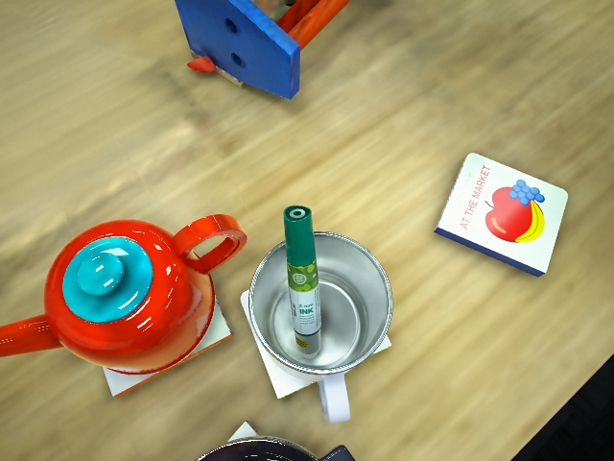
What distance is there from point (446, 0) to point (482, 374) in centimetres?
42.6

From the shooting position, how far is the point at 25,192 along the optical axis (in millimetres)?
401

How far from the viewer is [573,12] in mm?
502

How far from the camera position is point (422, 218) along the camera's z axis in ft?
1.307

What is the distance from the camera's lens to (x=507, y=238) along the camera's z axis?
37.7 centimetres

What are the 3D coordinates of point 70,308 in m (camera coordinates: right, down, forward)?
(-0.147, 0.049, 0.262)

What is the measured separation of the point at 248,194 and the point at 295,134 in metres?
0.081

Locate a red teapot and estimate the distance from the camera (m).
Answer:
(186,310), 0.284 m

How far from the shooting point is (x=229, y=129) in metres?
0.432

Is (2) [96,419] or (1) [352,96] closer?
(2) [96,419]

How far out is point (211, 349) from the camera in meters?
0.350

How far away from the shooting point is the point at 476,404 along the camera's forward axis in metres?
0.338

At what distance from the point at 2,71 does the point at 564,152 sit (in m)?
0.599

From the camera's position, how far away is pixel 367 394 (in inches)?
13.37

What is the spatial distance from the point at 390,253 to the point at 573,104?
10.60 inches

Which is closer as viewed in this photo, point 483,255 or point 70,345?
point 70,345

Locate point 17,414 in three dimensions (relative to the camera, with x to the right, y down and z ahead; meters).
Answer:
(-0.227, 0.144, 0.329)

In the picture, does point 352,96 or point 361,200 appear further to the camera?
point 352,96
